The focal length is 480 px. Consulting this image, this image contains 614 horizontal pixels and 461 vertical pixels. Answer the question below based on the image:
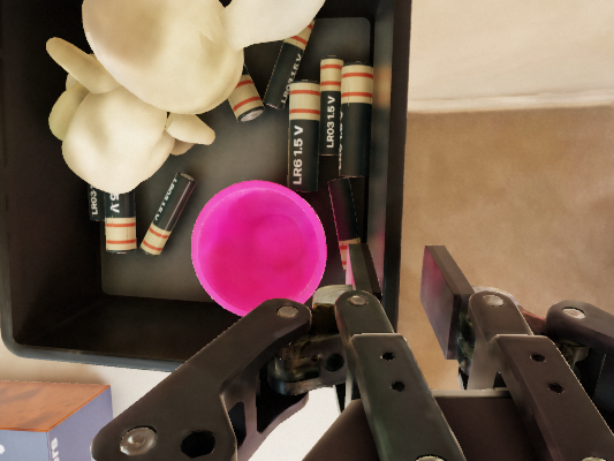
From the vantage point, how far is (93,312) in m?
0.241

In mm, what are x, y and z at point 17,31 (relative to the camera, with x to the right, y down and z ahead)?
(-123, -84, 207)

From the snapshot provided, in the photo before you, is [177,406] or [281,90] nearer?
[177,406]

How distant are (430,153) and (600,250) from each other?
1.618 ft

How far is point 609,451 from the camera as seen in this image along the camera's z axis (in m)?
0.073

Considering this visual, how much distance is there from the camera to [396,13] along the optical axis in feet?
0.557

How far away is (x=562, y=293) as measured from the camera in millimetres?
1232

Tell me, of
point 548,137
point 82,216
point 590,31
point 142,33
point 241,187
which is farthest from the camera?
point 548,137

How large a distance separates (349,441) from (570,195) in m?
1.305

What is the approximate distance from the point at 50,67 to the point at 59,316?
0.382 ft

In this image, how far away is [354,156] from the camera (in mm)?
212

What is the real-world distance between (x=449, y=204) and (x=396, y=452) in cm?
124.5

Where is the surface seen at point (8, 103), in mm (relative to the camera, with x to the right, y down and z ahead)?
(-125, -54, 206)

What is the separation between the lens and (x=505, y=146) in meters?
1.219

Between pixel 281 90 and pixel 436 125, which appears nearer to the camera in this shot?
pixel 281 90

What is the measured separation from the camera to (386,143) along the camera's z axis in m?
0.179

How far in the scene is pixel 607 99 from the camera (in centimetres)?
113.9
